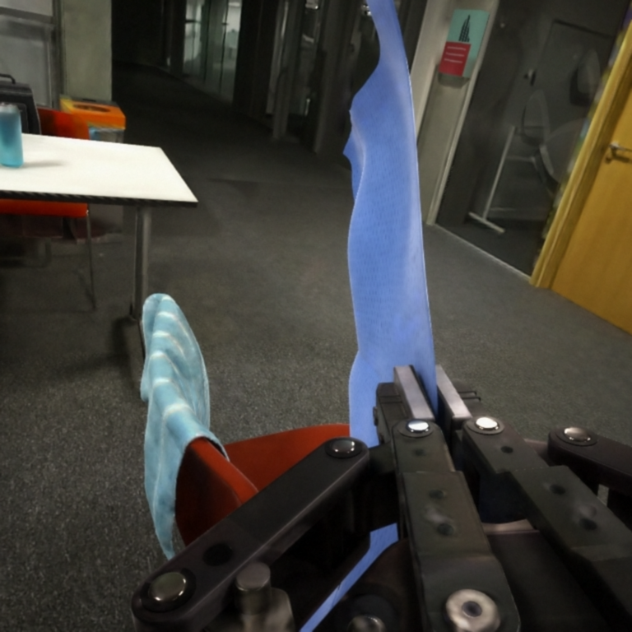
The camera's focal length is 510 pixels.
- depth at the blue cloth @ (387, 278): 0.23 m
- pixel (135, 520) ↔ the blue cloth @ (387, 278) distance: 1.36 m
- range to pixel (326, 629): 0.07 m
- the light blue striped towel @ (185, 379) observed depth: 0.74 m
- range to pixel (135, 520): 1.36 m
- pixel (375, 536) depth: 0.17 m
